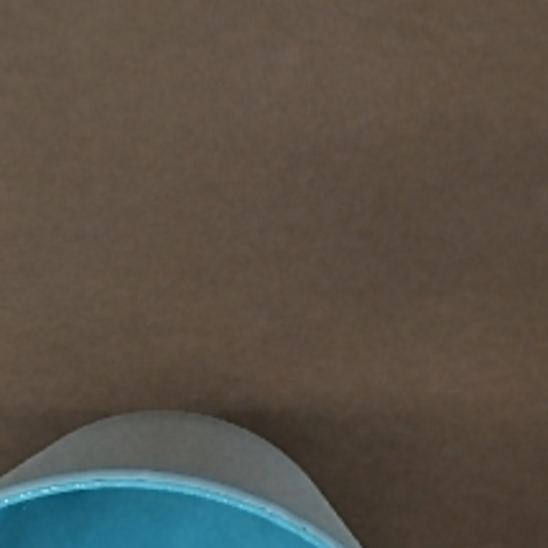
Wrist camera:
How far does the camera sit from the surface at (235, 80) in cm? Roughly is fine. Reply in plain English. By my estimate, the surface at (235, 80) is 23 centimeters from the camera.
Would you say the surface at (373, 421) sits under 10 centimeters away from the camera? No.
Tell me the distance from the viewpoint to the surface at (475, 52). Answer in cm. Roughly is fine. Reply in plain English. The surface at (475, 52) has a depth from the camera of 23 centimeters.
I want to know how far the surface at (460, 347) is from the camera. Answer in cm. Roughly is fine. Reply in plain English. By my estimate, the surface at (460, 347) is 24 centimeters from the camera.
Report the depth value at the surface at (87, 54). Answer in cm. Roughly is fine. Reply in plain English. Relative to the camera, the surface at (87, 54) sits at a depth of 23 centimeters.
What's the distance between the surface at (475, 52) and the surface at (248, 144) in cm? Roughly is fine. Reply in plain English. Between the surface at (475, 52) and the surface at (248, 144), the distance is 4 centimeters.
